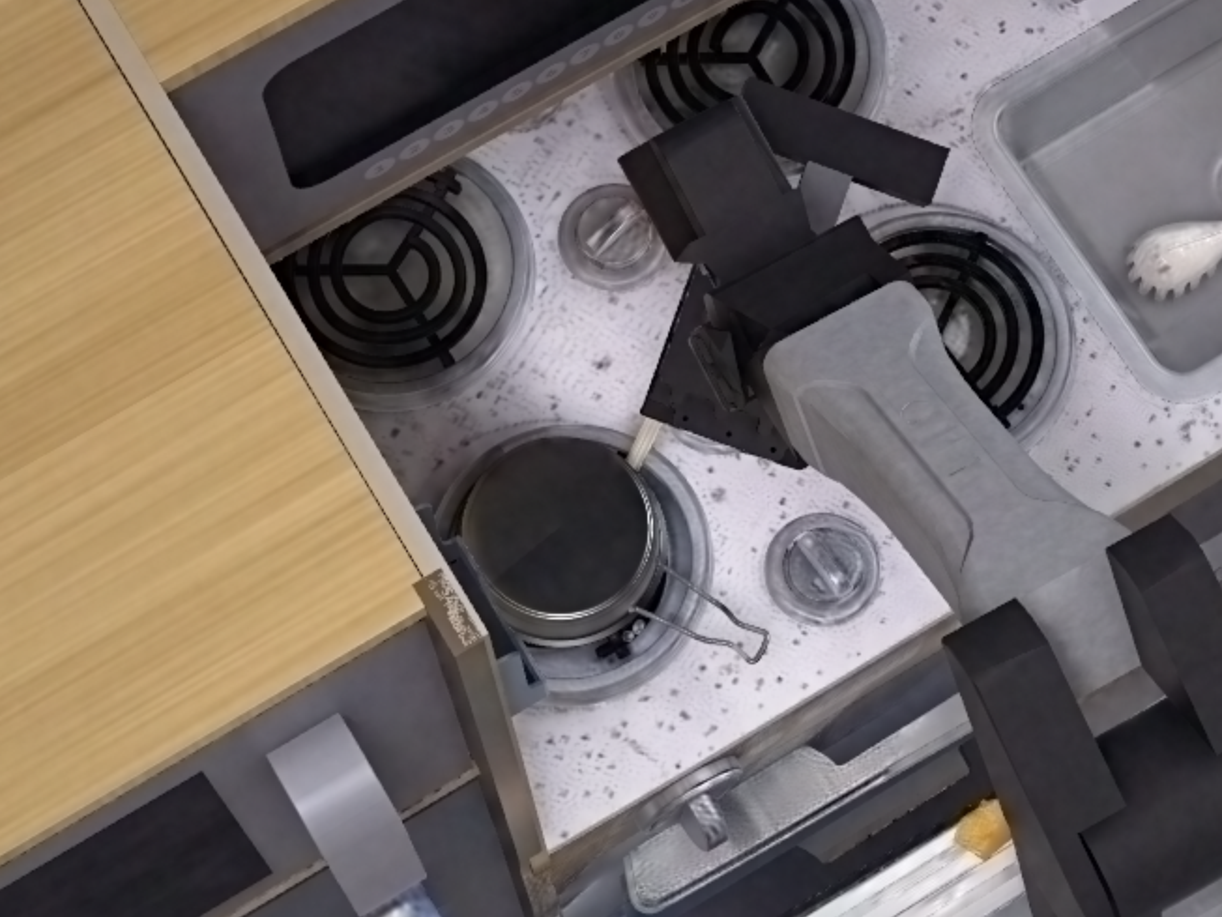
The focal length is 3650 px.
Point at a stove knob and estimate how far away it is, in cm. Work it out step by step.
Pixel: (620, 240)
Endpoints: (576, 232), (650, 232)
Size in pixels = 650 - 576 = 74 px
Physical size ≈ 3.5 cm
Distance from the camera = focal length · physical size / size in pixels = 3650 · 3.5 / 74 = 172.6 cm
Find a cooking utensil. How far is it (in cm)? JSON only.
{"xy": [1166, 247], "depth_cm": 178.7}
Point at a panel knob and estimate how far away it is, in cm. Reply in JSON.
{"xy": [700, 805], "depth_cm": 168.8}
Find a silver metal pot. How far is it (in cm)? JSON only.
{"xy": [581, 554], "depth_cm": 164.4}
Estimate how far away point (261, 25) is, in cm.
129.8
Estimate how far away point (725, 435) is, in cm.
155.9
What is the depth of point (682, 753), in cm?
166.2
